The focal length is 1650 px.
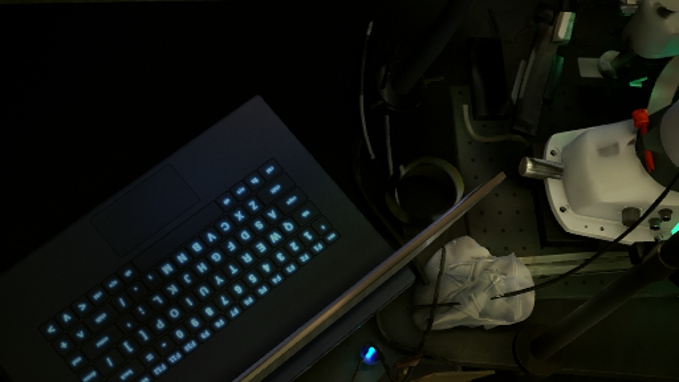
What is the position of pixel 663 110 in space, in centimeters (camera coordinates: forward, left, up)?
(206.0, -40.4, 10.0)

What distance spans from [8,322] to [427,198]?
56.8 cm

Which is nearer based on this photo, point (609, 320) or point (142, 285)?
point (142, 285)

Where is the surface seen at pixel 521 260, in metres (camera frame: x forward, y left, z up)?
(2.114, -0.233, -0.089)

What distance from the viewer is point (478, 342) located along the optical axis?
2.085 metres

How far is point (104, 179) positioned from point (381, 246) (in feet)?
1.162

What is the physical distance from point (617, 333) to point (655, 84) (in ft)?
1.121

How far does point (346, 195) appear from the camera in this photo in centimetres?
212.1

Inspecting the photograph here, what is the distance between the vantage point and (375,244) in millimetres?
2071

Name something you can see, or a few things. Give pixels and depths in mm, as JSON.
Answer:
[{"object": "laptop", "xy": [214, 218], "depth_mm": 2031}]

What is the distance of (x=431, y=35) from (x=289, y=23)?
0.238 metres

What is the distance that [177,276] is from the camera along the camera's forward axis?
6.526ft

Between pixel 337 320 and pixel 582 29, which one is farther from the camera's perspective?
pixel 582 29

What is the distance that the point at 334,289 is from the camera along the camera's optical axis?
80.05 inches

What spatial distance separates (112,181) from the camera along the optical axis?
6.716ft

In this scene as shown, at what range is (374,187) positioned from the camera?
2.136 meters

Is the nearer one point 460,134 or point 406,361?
point 406,361

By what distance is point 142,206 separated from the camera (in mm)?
2014
